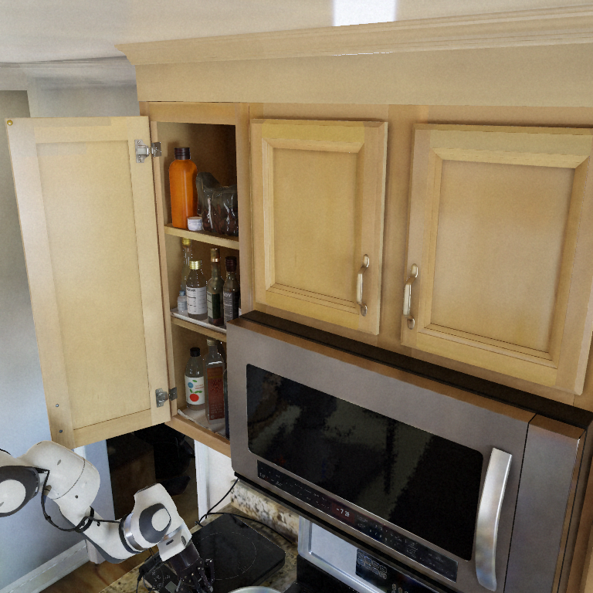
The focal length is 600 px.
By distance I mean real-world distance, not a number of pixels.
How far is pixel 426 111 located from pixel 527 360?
0.452 m

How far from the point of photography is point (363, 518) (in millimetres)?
1214

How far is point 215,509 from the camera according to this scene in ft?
7.512

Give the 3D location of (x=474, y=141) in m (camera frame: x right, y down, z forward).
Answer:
(0.284, -0.247, 0.952)

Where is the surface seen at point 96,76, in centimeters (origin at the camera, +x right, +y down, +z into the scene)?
(-70.0, -77.0, 208.3)

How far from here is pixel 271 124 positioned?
47.60 inches

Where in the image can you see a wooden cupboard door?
(118, 289)

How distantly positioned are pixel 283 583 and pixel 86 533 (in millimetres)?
664

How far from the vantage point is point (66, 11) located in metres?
0.876

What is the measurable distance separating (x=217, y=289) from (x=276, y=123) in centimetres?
51.4

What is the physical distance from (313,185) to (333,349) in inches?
13.04

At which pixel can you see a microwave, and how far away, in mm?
[299, 401], 1248 mm

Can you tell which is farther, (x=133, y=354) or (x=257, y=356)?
(x=133, y=354)

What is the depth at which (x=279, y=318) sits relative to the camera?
1.359 m

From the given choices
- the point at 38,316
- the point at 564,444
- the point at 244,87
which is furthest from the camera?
the point at 38,316

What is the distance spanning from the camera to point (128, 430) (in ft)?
5.524

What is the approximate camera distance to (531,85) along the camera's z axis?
899 mm

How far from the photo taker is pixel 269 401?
131.0 centimetres

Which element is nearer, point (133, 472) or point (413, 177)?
point (413, 177)
